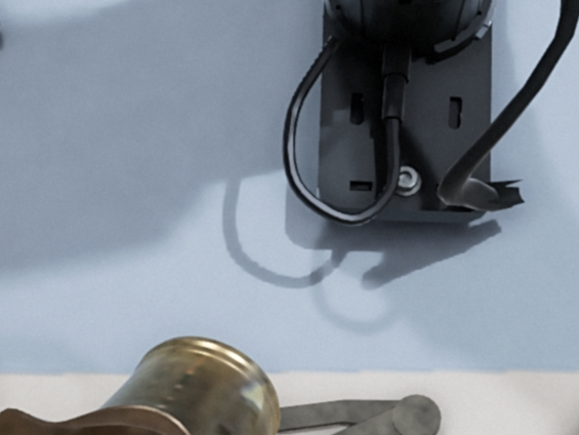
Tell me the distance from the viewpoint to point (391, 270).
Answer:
Close to 1.29 meters.
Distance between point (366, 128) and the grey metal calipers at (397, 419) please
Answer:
Approximately 0.12 meters.
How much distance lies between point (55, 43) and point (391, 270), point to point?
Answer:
I'd say 0.17 meters.
